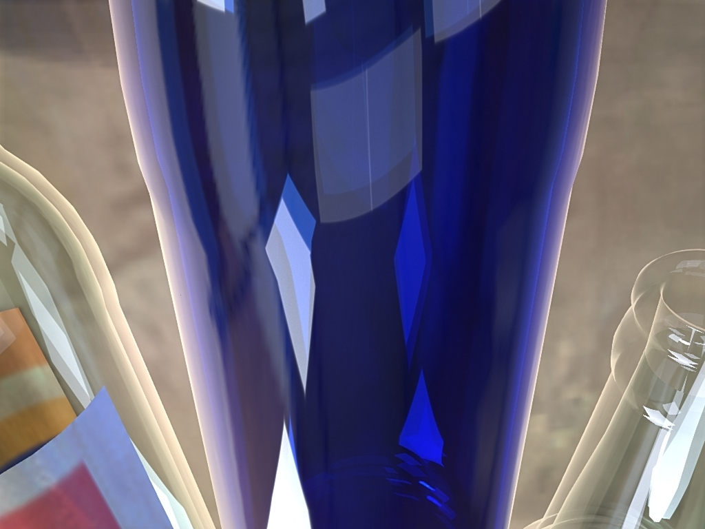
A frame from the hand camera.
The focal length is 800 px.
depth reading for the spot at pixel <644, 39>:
13.8 centimetres
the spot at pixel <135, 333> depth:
18.7 centimetres
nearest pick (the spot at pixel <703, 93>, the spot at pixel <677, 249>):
the spot at pixel <703, 93>
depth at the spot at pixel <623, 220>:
16.2 centimetres
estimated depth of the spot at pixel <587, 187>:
15.7 centimetres
